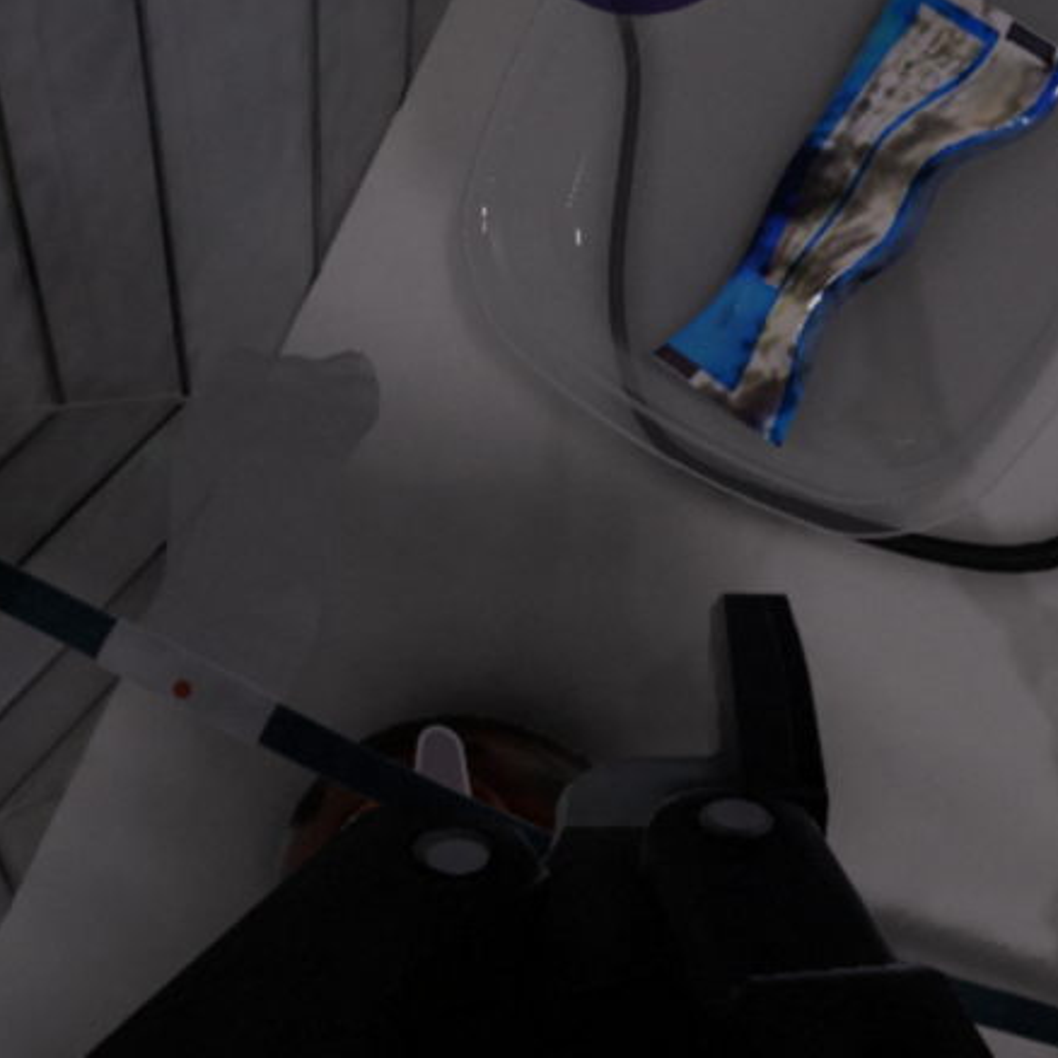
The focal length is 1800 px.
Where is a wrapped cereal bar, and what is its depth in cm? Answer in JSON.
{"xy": [945, 39], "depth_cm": 47.6}
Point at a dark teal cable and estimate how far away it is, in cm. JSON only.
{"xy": [240, 631], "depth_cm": 37.0}
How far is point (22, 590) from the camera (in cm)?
33.8
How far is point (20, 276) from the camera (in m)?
0.42
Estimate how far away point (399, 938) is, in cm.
10.2
